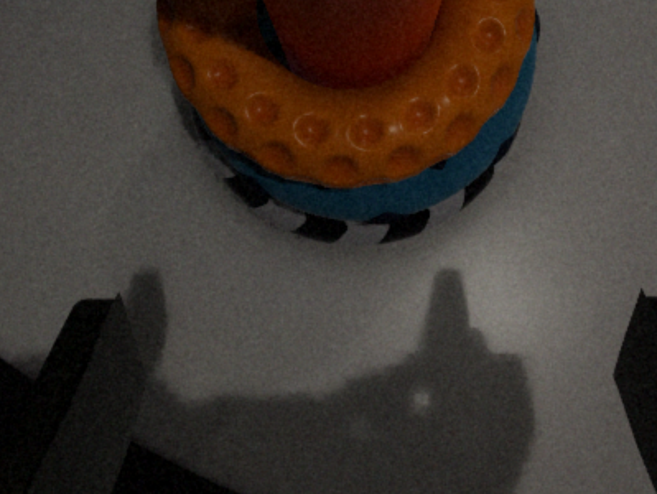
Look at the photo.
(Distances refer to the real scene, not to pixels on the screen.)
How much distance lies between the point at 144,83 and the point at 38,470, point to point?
16.3 cm
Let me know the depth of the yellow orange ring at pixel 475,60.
14.1 cm
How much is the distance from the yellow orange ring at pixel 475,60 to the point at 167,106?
11.9 cm
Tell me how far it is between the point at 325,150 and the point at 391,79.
2.3 cm
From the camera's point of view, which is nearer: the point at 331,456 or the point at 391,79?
The point at 391,79
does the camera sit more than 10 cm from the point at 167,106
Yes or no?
Yes
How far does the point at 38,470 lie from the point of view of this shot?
8.4 cm
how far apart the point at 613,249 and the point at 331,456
11.5 cm
